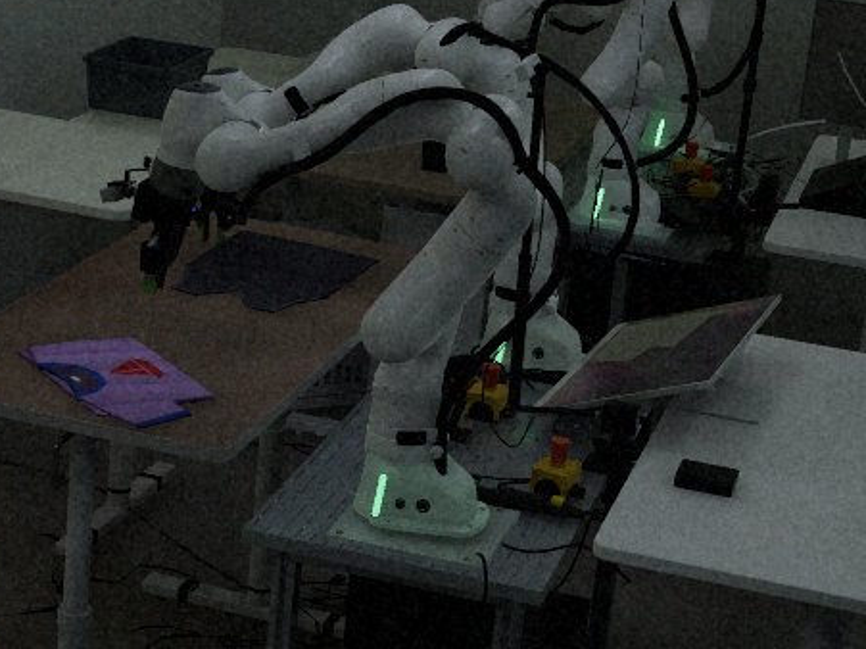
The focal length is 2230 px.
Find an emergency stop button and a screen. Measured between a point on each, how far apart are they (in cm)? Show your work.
Emergency stop button: at (555, 471), depth ≈ 381.7 cm
Screen: at (717, 336), depth ≈ 423.5 cm
Offset in the image plane ≈ 40.4 cm
Depth offset = 423.5 − 381.7 = 41.8 cm
Straight-line distance = √(offset in the image plane² + depth offset²) = √(40.4² + 41.8²) = 58.1 cm
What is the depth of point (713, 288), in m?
5.506
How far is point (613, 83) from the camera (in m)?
5.324
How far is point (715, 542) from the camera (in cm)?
361.6
